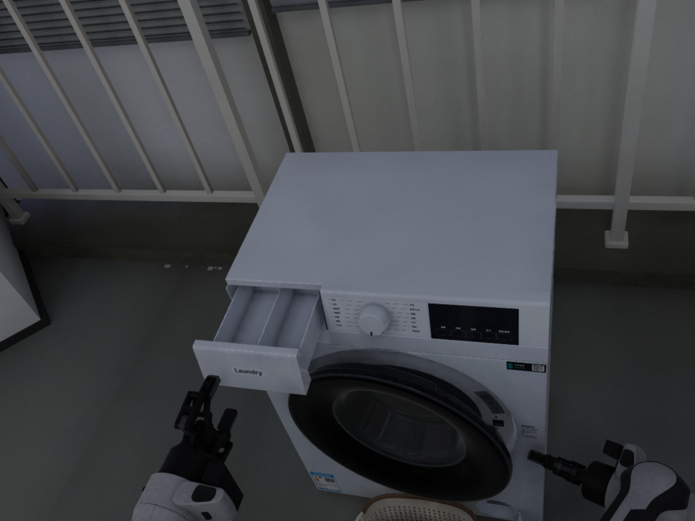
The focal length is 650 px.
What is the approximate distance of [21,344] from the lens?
246.1cm

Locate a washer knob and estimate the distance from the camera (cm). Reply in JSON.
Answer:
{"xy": [374, 321], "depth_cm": 113.5}

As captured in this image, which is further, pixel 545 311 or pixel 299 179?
pixel 299 179

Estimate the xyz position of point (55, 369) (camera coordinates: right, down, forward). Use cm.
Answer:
(-105.3, 39.2, 233.8)

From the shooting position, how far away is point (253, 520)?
1797 mm

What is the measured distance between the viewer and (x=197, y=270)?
8.376 ft

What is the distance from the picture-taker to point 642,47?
1631mm

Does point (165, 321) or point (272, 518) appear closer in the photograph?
point (272, 518)

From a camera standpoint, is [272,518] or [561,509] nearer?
[561,509]

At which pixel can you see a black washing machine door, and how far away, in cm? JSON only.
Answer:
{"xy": [451, 442], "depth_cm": 132.7}

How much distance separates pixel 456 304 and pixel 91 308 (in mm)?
1851

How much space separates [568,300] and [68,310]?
185.9 cm

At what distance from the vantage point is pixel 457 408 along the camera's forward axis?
1168mm

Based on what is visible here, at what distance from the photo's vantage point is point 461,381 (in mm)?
1258

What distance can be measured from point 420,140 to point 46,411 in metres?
1.548

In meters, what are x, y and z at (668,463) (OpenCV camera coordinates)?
(0.829, 0.524, 1.681)

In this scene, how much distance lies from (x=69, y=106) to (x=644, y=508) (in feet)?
7.096

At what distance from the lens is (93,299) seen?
100.72 inches

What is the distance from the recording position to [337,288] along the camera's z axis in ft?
3.821
